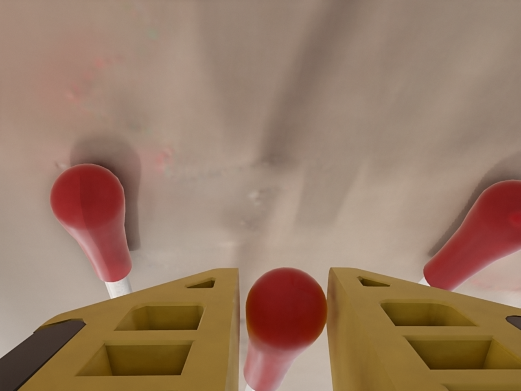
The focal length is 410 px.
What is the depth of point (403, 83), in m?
0.08
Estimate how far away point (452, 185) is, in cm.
10.1
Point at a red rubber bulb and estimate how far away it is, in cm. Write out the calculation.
Pixel: (271, 301)
Endpoints: (246, 328), (322, 330)
Apparent size = √((322 - 246)² + (330 - 328)²) = 76 px
Actual size ≈ 1.4 cm
Distance from the camera = focal length · actual size / apparent size = 410 · 1.4 / 76 = 7.6 cm
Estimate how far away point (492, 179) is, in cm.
9.9
